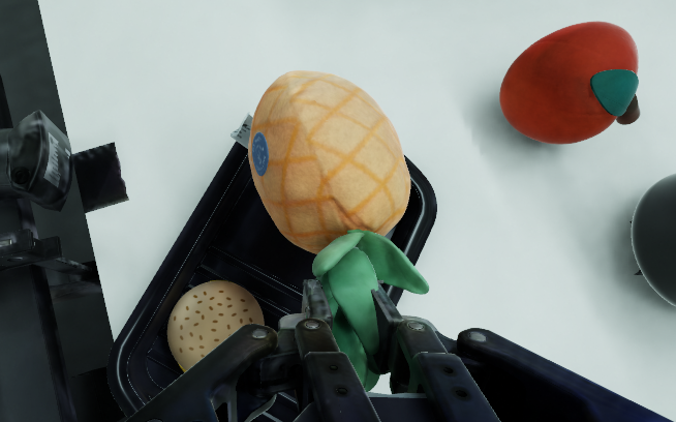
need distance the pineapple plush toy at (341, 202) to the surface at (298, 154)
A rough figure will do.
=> 3cm
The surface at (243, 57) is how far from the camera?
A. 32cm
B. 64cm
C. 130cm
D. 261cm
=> A
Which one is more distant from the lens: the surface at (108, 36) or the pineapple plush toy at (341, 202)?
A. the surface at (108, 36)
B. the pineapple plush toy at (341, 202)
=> A
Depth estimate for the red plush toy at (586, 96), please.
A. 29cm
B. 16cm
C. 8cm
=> A
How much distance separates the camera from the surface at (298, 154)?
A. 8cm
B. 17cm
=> B
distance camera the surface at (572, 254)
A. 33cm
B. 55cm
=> A
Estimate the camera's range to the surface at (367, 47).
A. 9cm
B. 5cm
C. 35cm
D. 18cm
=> C
